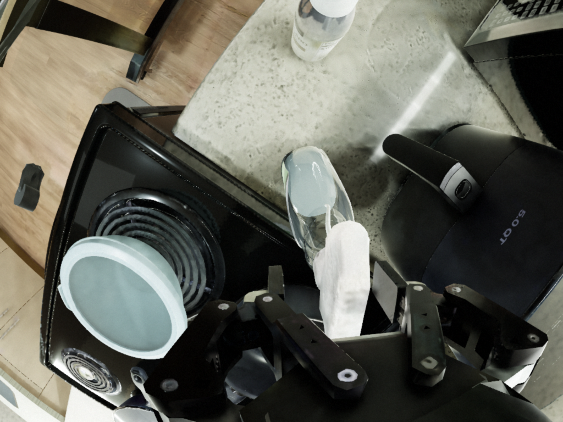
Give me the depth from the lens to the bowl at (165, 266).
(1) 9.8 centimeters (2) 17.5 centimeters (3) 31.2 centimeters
(3) 31.2 centimeters
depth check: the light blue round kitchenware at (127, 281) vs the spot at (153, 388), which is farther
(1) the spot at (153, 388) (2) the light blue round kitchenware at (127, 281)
(2) the light blue round kitchenware at (127, 281)
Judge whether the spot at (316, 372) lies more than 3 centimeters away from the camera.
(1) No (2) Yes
(2) Yes
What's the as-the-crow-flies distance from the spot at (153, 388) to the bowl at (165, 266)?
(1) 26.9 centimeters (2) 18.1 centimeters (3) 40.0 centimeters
(1) 26.9 centimeters
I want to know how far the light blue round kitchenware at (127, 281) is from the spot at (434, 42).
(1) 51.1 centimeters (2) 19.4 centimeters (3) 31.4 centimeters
(1) 51.1 centimeters
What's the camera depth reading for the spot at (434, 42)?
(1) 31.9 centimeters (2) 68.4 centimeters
(1) 31.9 centimeters
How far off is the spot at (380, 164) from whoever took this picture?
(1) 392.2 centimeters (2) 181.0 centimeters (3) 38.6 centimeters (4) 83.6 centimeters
(3) 38.6 centimeters
